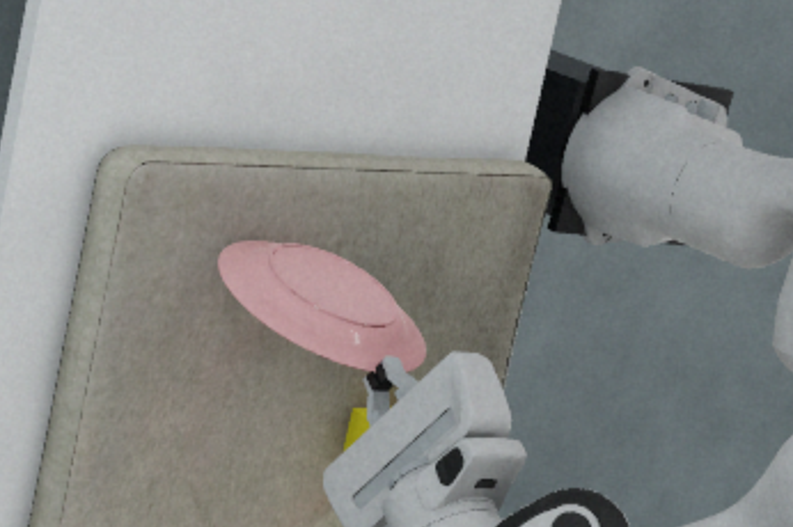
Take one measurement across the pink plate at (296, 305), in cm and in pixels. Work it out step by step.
Real size ≈ 19.9 cm
Opposite edges: (221, 252), (426, 354)
Size in pixels = sqrt((426 - 221)^2 + (354 - 252)^2) = 229 px
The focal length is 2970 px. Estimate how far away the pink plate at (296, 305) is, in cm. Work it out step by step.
Depth = focal length * real size / size in pixels = 2970 * 19.9 / 229 = 258.1 cm
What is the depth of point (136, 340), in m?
2.596
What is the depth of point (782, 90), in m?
4.162
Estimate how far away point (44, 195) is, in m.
2.554
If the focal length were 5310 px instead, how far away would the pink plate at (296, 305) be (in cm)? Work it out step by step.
Depth = focal length * real size / size in pixels = 5310 * 19.9 / 229 = 461.4 cm
